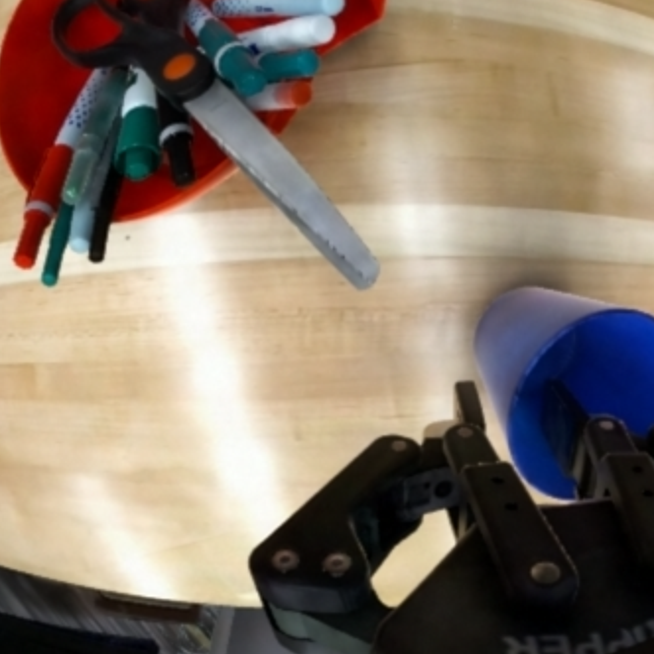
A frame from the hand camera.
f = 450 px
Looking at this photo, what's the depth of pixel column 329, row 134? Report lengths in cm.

Measured from the camera, pixel column 329, row 134 is 21.1 cm away.

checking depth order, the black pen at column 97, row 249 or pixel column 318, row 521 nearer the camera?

In this photo, of the black pen at column 97, row 249 and pixel column 318, row 521, the one closer to the camera is pixel column 318, row 521.

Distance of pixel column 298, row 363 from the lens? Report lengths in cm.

Pixel column 298, row 363 lies at roughly 24.3 cm from the camera.

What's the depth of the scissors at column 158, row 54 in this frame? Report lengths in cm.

Measured from the camera, the scissors at column 158, row 54 is 13.1 cm away.

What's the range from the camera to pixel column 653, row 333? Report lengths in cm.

Seen from the camera, pixel column 653, row 333 lies at a depth of 14.3 cm.

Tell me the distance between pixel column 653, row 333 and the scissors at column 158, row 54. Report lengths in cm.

Measured point to point, pixel column 653, row 333 and the scissors at column 158, row 54 are 21.3 cm apart.

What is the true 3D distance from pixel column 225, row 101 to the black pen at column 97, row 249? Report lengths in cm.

The distance separating pixel column 225, row 101 and the black pen at column 97, row 249 is roughly 6.1 cm.

